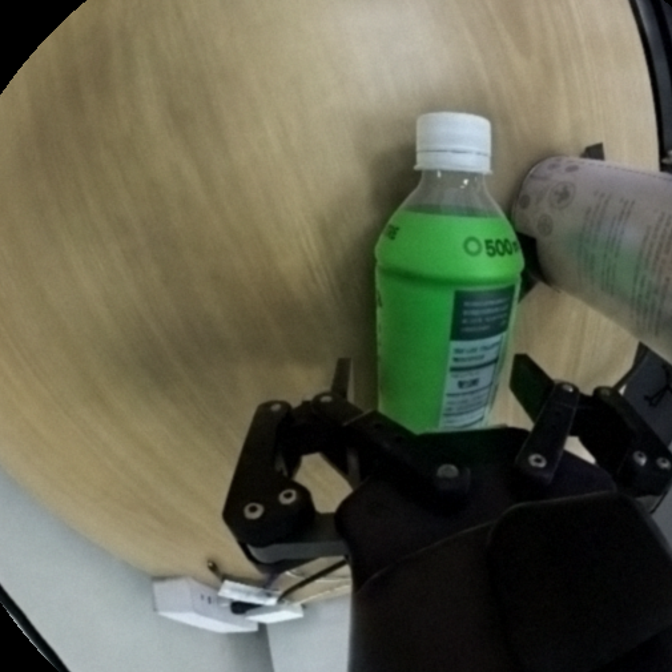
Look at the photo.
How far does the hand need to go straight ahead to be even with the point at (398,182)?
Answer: 0.6 centimetres forward.
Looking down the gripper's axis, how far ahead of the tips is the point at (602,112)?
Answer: Still 3.6 centimetres.
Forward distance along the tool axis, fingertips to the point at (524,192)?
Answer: Around 1.7 centimetres to go.
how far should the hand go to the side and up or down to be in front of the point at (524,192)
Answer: Shift it 5.4 centimetres to the right and 9.8 centimetres up.
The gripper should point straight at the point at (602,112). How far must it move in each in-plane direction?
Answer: That's 13.1 centimetres to the right and 17.6 centimetres up.
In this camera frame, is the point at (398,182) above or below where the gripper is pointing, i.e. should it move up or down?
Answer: Needs to go up.
